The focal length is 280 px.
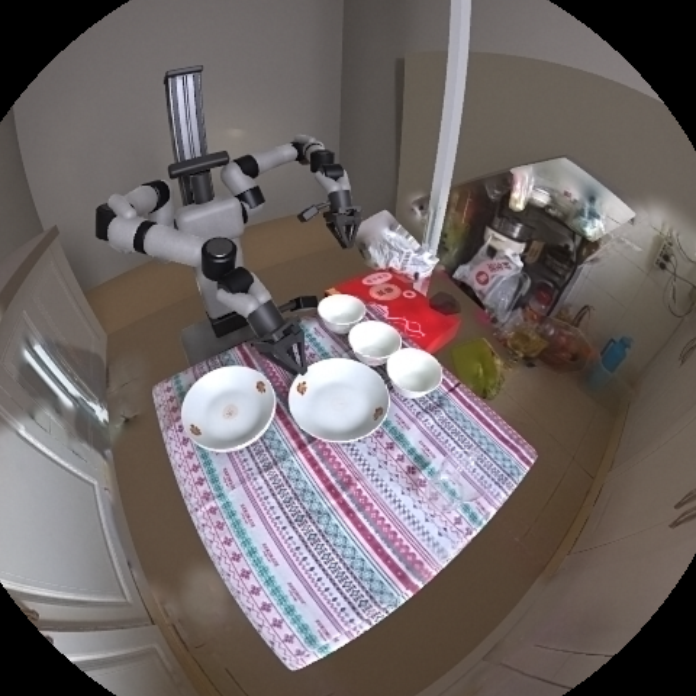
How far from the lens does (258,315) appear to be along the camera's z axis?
445 mm

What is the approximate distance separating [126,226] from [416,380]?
2.082 ft

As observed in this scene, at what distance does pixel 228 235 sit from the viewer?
2.428 feet

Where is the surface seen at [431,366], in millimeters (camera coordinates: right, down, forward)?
(163, 35, 534)

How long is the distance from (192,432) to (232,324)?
776 millimetres

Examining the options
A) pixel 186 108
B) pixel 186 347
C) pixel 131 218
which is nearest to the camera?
pixel 131 218

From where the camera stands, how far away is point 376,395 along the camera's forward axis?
1.682 feet

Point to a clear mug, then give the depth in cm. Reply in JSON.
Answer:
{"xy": [458, 483], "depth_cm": 39.2}

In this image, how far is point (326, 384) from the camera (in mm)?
537

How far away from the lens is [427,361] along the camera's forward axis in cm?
54.0

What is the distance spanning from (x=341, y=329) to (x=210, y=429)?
0.338 metres

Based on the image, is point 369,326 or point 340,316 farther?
point 340,316

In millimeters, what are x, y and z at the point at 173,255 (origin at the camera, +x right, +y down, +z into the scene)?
(-306, -164, 413)

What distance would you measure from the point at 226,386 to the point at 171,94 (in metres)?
0.832

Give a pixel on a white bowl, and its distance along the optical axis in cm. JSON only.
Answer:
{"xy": [415, 370], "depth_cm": 55.8}

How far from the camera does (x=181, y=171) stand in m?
0.560

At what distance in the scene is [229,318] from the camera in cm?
109.2

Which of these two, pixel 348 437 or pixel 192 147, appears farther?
pixel 192 147

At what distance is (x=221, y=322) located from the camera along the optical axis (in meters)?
1.076

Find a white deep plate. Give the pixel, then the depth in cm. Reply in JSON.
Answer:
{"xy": [318, 400], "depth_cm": 51.0}
